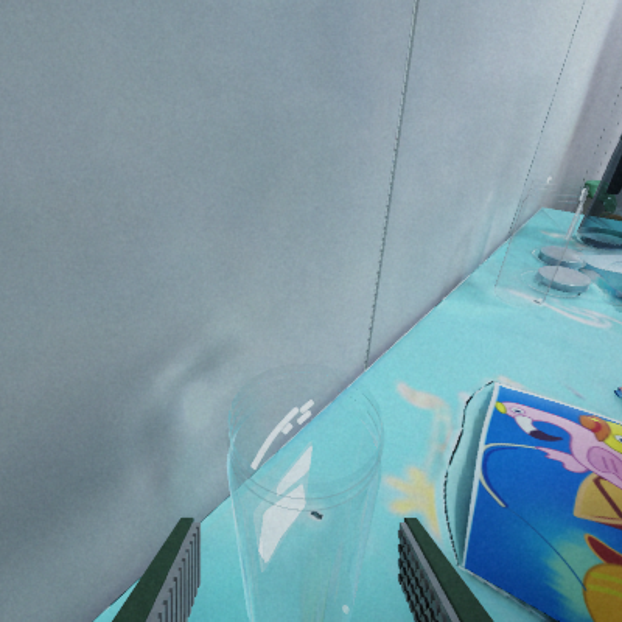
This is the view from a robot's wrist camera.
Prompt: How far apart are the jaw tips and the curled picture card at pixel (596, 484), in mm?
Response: About 168 mm.

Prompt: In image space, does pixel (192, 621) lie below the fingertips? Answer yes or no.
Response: Yes.

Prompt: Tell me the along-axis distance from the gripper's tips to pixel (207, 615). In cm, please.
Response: About 2.5 cm.

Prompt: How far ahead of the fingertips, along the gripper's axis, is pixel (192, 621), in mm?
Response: About 23 mm.

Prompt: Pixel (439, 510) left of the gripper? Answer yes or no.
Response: No.

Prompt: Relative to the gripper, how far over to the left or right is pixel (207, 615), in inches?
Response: 1.6 in left.

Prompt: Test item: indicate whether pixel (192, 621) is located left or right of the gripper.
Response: Left.

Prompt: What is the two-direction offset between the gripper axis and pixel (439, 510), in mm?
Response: 79 mm right, then 23 mm down.

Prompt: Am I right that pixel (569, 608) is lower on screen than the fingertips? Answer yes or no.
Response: Yes.

